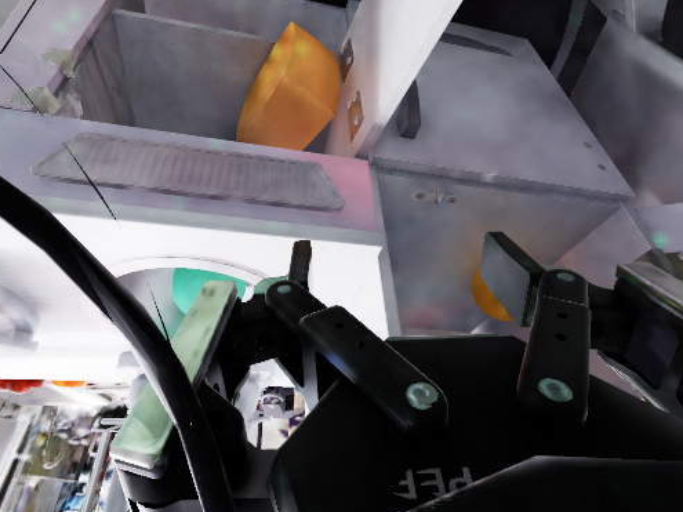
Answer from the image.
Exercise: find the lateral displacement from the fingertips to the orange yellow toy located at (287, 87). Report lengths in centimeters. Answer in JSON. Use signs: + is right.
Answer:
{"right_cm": -5.9}
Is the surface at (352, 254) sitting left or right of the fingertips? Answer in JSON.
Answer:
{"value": "left"}
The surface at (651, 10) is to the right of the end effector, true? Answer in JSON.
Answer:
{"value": true}
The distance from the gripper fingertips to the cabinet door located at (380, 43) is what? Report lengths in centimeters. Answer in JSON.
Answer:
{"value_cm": 21.4}
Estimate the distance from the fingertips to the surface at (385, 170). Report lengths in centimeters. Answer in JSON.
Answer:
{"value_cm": 16.5}
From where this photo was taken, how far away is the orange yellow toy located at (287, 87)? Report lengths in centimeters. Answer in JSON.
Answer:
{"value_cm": 33.9}
